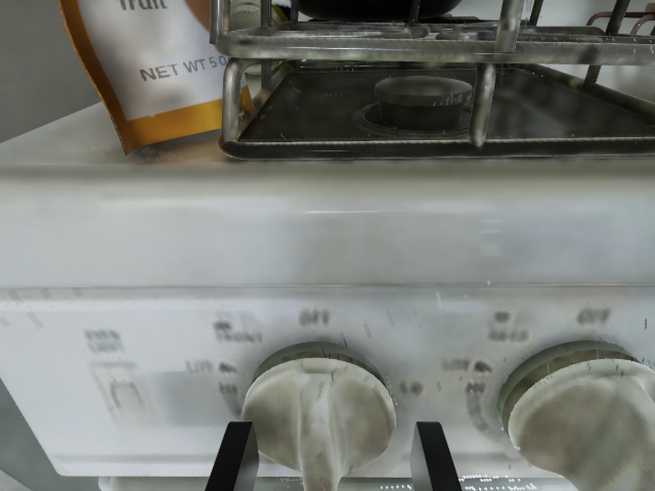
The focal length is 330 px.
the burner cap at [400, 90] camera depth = 20.0 cm
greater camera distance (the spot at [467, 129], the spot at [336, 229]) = The spot at [467, 129]
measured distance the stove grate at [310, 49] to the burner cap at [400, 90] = 10.0 cm
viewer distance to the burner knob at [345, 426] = 10.4 cm
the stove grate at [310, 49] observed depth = 11.7 cm
